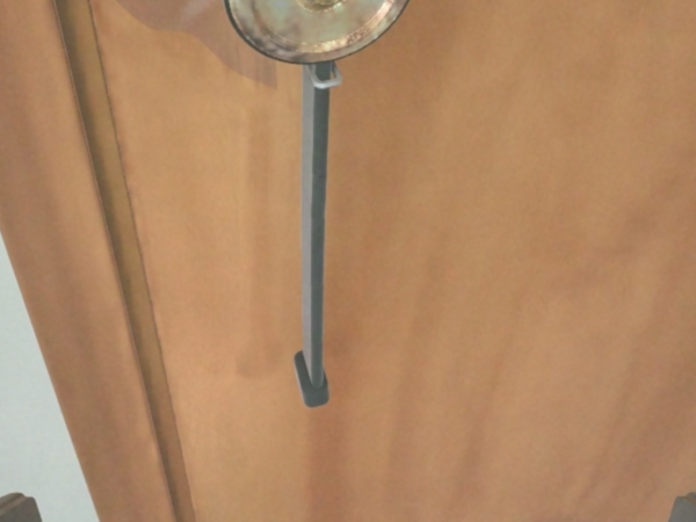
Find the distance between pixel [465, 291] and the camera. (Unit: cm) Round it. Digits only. 52
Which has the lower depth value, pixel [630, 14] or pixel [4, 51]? pixel [4, 51]
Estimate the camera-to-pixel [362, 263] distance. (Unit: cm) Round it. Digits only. 48
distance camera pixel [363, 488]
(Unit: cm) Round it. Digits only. 63
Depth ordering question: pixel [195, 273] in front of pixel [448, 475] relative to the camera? Yep
